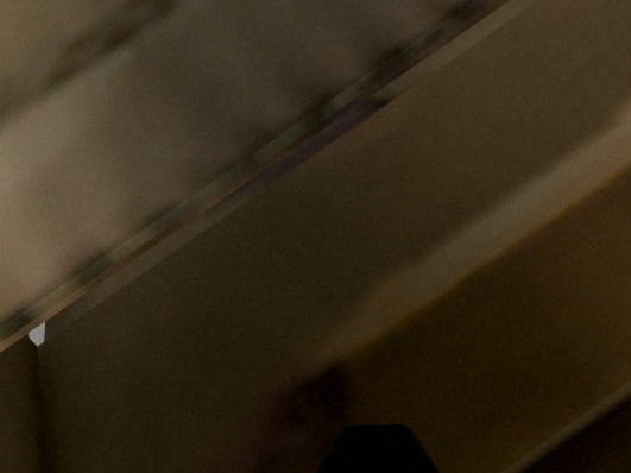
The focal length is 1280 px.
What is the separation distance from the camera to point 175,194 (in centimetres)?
10.7

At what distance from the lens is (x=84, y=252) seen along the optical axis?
0.108 m

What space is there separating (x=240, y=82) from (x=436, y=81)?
0.193 m

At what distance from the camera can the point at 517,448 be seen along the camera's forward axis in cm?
18.4

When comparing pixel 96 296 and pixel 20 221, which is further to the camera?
pixel 96 296

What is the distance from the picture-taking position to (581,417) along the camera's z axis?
0.181 m

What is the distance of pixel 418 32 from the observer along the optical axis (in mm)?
106

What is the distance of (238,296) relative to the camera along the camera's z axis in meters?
0.270

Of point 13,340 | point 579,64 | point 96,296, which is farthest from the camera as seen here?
point 96,296

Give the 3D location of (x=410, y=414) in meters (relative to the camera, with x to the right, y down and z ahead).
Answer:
(0.015, 0.029, 0.205)

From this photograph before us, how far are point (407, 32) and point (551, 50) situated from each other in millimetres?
179

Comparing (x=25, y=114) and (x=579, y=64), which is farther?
(x=579, y=64)

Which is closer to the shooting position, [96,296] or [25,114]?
[25,114]

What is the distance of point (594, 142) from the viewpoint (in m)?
0.238

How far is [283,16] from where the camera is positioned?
0.113 meters

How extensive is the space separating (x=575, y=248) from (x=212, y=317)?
0.086 meters

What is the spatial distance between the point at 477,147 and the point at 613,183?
0.145 feet

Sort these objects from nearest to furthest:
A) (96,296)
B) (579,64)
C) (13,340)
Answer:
(13,340) < (579,64) < (96,296)

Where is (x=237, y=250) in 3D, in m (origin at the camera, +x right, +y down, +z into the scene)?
(-0.017, 0.003, 0.287)

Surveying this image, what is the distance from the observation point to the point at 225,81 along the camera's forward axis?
112 millimetres

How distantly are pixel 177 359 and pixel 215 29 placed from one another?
155 mm

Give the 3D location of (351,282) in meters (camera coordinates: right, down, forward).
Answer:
(0.007, 0.009, 0.248)
